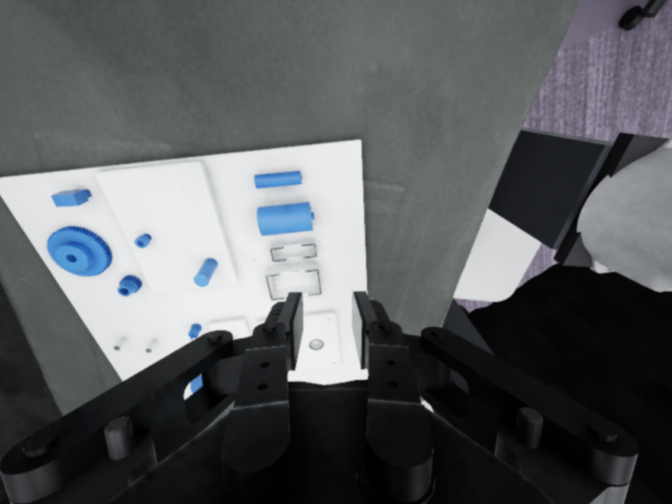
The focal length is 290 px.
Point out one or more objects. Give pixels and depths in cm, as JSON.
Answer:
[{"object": "small blue gear", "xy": [131, 281], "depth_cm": 36.0}, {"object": "blue block", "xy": [77, 198], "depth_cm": 29.4}, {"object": "large blue cylinder", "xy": [284, 221], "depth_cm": 31.6}, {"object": "thin blue rod", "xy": [287, 177], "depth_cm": 31.2}, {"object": "large blue gear", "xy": [92, 254], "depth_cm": 33.8}, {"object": "blue peg", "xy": [201, 279], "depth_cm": 32.1}]

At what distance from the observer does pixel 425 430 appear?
2.21 inches

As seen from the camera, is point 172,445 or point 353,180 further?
point 353,180

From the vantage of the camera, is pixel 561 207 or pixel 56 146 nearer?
pixel 56 146

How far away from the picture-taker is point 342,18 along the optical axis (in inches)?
10.56

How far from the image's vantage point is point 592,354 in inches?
40.70

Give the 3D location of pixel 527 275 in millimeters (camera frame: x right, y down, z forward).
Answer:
(901, 108, 1384)

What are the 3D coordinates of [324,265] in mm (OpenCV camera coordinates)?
(-15, 17, 384)

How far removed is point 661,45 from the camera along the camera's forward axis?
972mm

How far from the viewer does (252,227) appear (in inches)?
13.79

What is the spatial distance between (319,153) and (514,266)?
1019 mm

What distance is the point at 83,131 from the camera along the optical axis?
11.53 inches

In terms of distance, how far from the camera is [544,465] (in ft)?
0.214

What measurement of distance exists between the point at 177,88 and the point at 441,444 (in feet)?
1.130

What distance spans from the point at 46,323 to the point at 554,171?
2.406 ft

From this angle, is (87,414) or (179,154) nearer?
(87,414)

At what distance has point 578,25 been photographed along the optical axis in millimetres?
924

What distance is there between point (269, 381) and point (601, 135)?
59.40 inches
